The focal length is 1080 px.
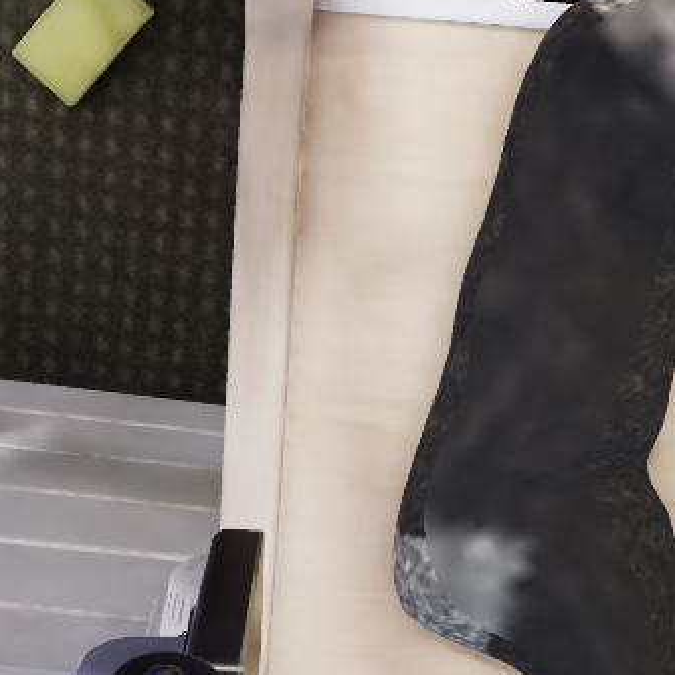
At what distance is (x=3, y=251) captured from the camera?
1.06m

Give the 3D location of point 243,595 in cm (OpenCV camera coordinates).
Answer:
(-1.2, 3.2, 13.1)

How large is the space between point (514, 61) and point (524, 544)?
15.2 cm

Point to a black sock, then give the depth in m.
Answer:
[510,455], 0.343 m

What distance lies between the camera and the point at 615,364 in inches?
13.26

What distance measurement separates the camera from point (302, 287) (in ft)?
1.16

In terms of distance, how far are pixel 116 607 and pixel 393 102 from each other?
0.34 meters

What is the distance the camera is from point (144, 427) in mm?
841

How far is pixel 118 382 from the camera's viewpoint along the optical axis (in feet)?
3.58

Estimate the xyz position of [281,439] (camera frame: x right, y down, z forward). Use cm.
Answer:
(-1.9, 3.5, 36.4)

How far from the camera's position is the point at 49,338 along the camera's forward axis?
1.08 meters

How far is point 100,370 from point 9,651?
59.1 cm

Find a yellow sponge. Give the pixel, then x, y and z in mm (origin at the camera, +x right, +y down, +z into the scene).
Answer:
[49, 51], at (-257, -252, 990)

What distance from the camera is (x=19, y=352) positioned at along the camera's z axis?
3.548 feet

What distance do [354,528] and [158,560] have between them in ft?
0.92

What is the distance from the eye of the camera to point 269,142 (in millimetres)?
340
